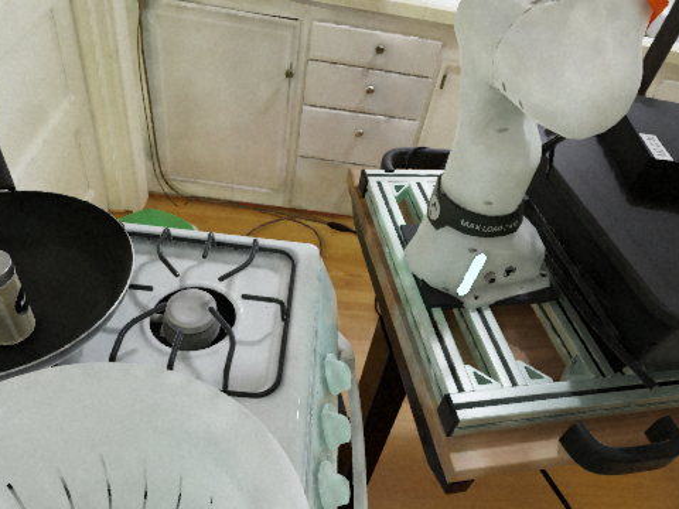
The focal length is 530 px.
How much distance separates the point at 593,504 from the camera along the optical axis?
1.513 metres

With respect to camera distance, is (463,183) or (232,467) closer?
(232,467)

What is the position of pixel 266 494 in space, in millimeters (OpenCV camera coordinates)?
(-43, 143, 317)

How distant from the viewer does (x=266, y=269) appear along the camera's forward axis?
2.407 feet

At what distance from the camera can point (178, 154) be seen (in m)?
2.049

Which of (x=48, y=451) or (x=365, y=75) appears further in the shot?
(x=365, y=75)

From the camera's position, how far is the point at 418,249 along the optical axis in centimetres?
77.1

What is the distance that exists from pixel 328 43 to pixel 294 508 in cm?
166.0

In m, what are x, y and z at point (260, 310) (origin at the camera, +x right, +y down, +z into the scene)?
(-0.100, 0.071, 0.682)

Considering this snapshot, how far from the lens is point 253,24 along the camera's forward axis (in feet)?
5.593

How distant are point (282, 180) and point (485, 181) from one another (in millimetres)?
1555

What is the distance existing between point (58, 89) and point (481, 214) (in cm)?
138.7

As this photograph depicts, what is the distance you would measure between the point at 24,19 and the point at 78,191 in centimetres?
60.3

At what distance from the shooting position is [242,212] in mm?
2185

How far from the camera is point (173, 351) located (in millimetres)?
558

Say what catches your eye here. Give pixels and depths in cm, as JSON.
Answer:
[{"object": "stove grate", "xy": [208, 242], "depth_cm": 68.1}, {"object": "black box", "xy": [675, 157], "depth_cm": 74.3}, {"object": "drawer", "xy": [317, 122], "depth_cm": 194.2}]

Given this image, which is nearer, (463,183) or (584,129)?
(584,129)

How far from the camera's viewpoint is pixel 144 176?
208.0 centimetres
